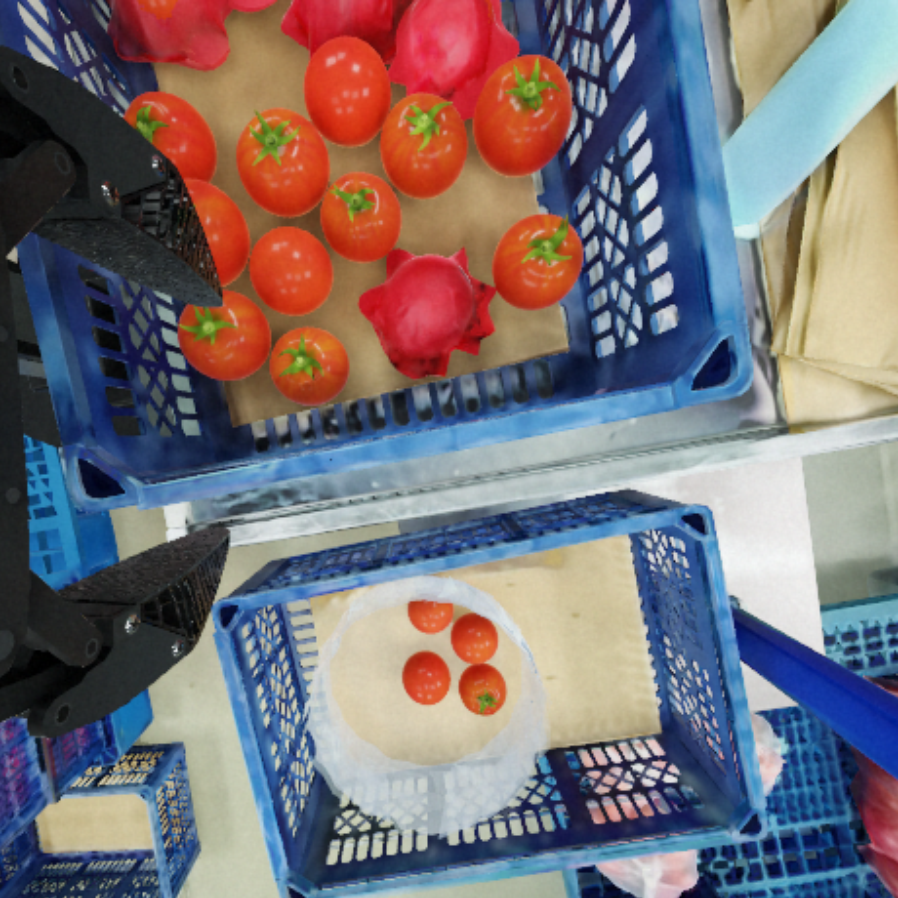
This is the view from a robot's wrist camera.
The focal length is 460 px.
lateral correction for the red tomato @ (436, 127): right
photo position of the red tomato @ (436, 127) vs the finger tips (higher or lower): higher
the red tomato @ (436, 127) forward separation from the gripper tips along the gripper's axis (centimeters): 12.3
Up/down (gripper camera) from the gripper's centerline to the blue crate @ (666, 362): up
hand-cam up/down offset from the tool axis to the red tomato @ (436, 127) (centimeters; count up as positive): 18.6
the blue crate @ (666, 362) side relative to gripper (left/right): right
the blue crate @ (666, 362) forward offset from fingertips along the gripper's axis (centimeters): 9.0
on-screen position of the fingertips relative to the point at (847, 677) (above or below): above
